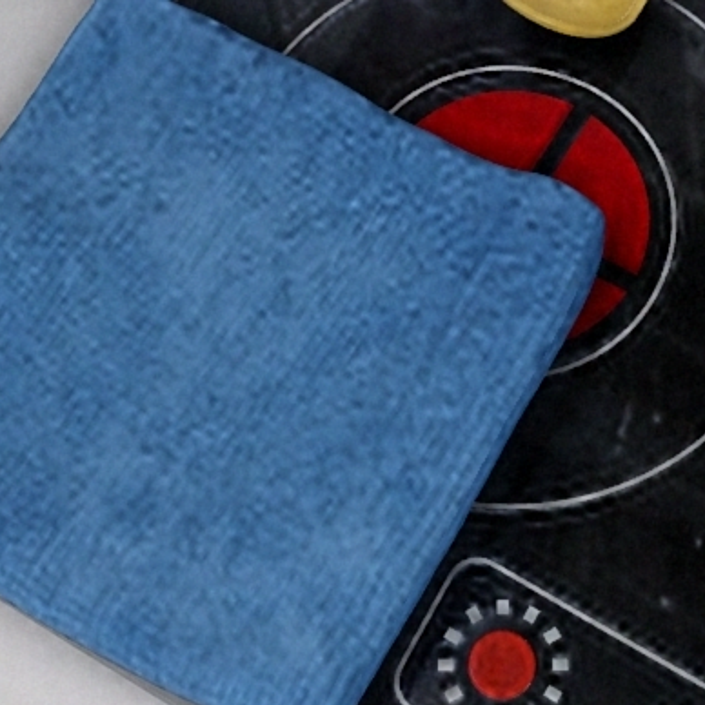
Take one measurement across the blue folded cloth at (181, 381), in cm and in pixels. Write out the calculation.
Physical size ≈ 10.9 cm
Edge pixels: (46, 626), (346, 86)
Apparent size = √((346 - 46)² + (626 - 86)²) = 618 px
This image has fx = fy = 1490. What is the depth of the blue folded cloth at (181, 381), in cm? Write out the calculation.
Distance from the camera = focal length · physical size / apparent size = 1490 · 10.9 / 618 = 26.3 cm
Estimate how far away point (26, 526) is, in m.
0.251
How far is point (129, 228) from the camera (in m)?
0.264
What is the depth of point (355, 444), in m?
0.253
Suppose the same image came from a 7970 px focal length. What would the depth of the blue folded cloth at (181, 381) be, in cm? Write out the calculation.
Distance from the camera = focal length · physical size / apparent size = 7970 · 10.9 / 618 = 140.6 cm
